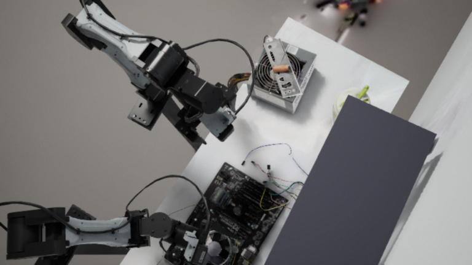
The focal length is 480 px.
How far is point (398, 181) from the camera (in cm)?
86.7
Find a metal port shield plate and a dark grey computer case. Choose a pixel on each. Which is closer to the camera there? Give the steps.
Metal port shield plate: pixel (275, 49), depth ≈ 130.6 cm
Dark grey computer case: pixel (354, 211), depth ≈ 86.1 cm
Compare the depths: 86.1 < 130.6
Answer: dark grey computer case
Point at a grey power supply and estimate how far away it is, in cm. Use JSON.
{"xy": [263, 86], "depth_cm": 134.4}
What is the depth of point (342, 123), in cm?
90.3
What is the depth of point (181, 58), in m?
0.926
